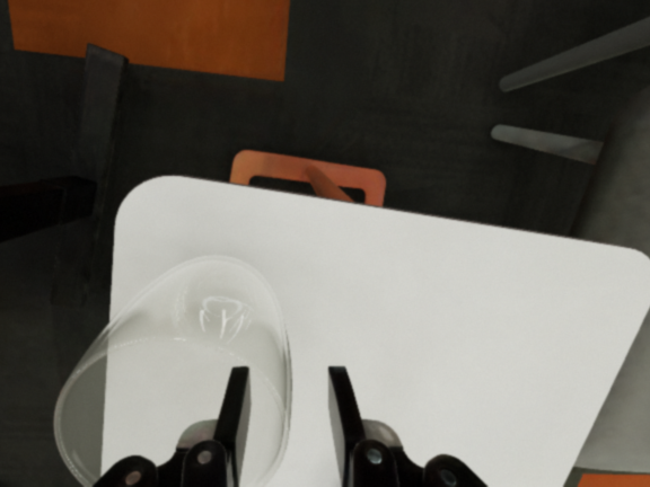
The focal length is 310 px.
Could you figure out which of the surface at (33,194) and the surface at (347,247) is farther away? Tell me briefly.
The surface at (33,194) is further away.
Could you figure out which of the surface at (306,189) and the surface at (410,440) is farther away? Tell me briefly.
The surface at (306,189) is further away.
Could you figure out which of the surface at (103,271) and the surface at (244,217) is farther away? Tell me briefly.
The surface at (103,271) is further away.
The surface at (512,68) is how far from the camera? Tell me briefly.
83.7 cm from the camera.
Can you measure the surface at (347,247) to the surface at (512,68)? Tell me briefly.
About 87.2 cm apart.
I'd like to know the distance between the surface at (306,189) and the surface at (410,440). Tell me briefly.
That's roughly 64.4 cm.
